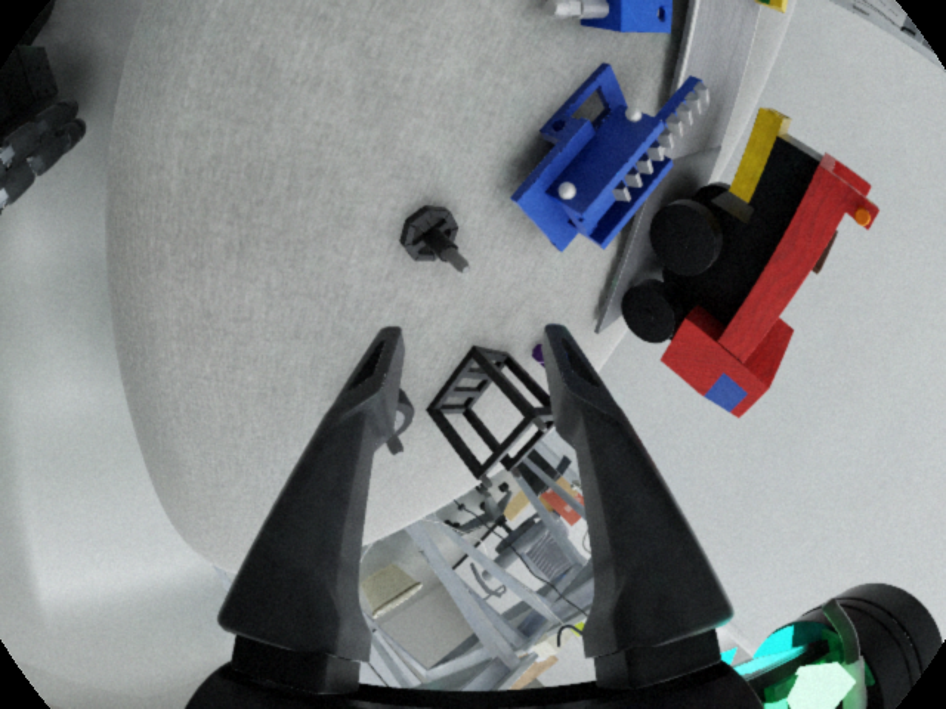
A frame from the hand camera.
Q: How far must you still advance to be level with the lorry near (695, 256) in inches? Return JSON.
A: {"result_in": 4}
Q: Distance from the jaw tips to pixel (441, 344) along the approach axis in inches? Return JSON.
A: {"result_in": 2}
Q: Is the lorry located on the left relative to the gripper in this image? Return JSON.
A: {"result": false}
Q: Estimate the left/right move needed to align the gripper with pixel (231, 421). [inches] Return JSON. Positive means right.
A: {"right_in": -4}
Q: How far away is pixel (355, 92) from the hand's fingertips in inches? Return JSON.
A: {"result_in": 3}
